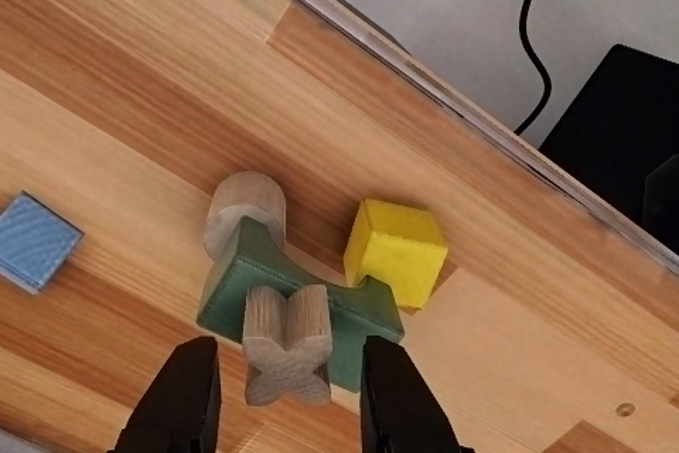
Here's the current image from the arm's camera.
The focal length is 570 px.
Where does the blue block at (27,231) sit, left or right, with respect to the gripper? left
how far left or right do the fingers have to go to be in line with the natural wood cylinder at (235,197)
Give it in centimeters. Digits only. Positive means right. -1.9
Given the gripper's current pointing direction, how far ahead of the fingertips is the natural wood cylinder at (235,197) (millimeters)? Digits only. 54
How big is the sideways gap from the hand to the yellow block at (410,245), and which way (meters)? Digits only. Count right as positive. 0.042
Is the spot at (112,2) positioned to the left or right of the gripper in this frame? left
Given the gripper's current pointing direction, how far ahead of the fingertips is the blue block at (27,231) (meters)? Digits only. 0.069
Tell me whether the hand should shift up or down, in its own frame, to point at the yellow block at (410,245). up
